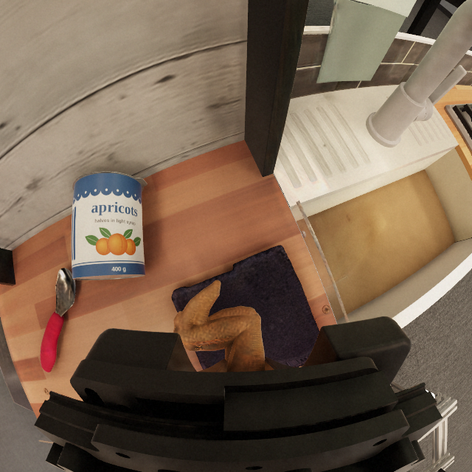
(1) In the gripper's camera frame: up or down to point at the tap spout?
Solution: Up.
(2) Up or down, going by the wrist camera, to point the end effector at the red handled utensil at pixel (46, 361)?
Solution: Down.
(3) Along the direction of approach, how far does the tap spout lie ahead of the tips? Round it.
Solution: Roughly 7 cm.
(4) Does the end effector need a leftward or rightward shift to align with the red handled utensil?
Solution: Left.
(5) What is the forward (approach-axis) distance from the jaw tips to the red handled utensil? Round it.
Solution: Roughly 1 cm.
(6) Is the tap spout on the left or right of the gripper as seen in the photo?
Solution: Right.
